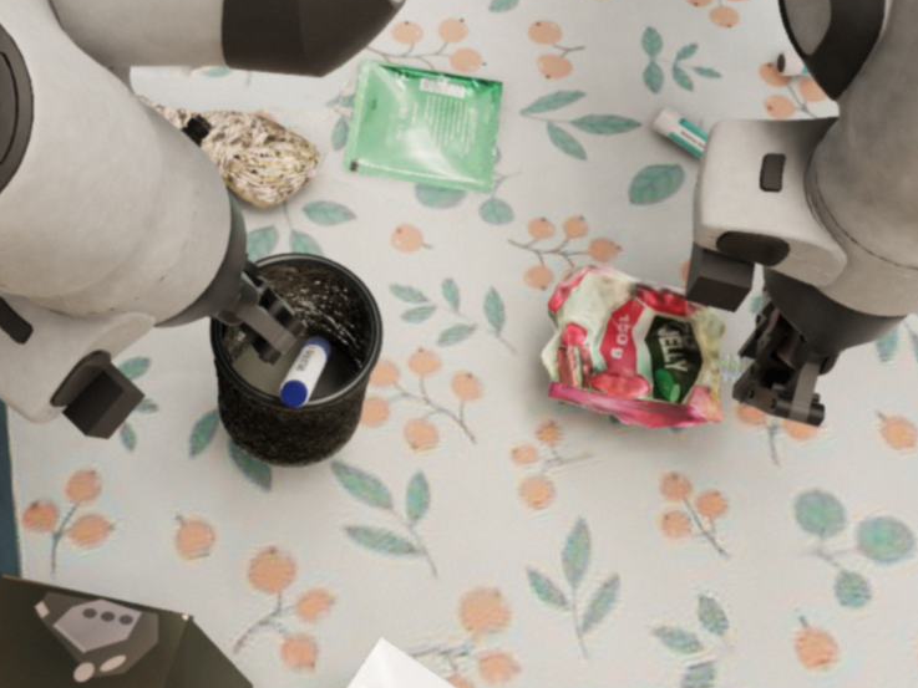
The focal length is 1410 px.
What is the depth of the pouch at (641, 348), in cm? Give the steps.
True size ≈ 8.4 cm
Endpoints: (621, 420), (660, 285)
Size in pixels = √((660 - 621)² + (420 - 285)²) = 141 px
Depth = focal length · true size / size in pixels = 1410 · 8.4 / 141 = 84.0 cm
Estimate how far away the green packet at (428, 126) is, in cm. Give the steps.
True size ≈ 10.0 cm
Endpoints: (351, 113), (496, 138)
Size in pixels = √((496 - 351)² + (138 - 113)²) = 147 px
Depth = focal length · true size / size in pixels = 1410 · 10.0 / 147 = 95.9 cm
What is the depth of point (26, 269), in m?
0.460
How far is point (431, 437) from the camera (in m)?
0.856
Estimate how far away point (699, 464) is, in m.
0.856
